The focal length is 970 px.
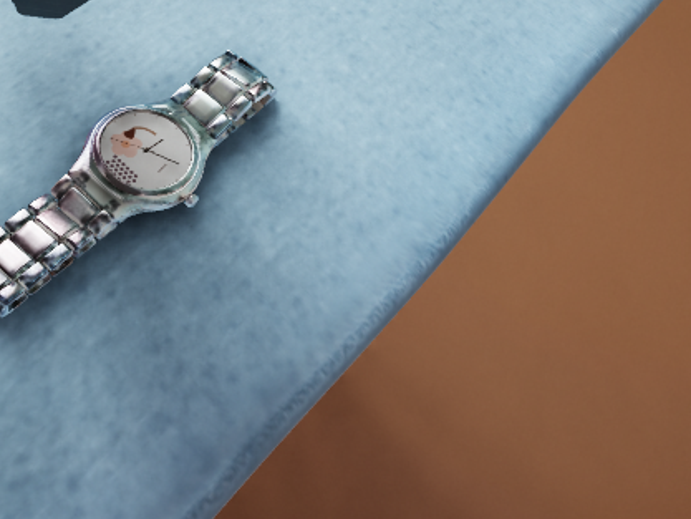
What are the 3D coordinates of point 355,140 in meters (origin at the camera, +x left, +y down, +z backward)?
(-0.002, -0.032, -0.264)

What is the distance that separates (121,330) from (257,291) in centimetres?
3.5

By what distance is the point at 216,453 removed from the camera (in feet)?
0.707

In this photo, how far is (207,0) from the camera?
268mm

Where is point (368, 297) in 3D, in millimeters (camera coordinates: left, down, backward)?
(-5, 9, -246)

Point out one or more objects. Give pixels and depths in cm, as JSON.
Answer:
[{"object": "silver wristwatch", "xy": [161, 158], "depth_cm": 23.5}]

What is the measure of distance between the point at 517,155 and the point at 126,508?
144 millimetres

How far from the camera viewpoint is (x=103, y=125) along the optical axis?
232 millimetres

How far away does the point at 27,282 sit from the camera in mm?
211

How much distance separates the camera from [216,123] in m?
0.244

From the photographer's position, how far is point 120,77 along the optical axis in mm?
248

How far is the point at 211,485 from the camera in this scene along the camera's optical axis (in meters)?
0.212

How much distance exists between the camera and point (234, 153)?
0.250 m
